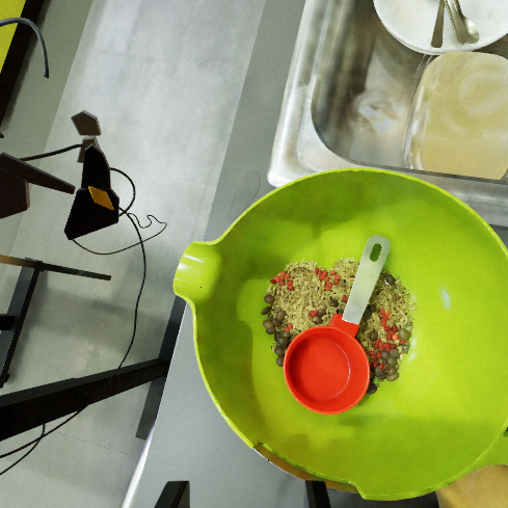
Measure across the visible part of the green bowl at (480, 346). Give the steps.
Real span ~ 18.8 cm
Edge pixels: (349, 168), (426, 494)
Span in pixels = sqrt((426 - 349)**2 + (494 - 168)**2) = 335 px
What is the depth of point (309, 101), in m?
0.263
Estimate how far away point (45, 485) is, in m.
1.115
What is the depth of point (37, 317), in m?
1.206
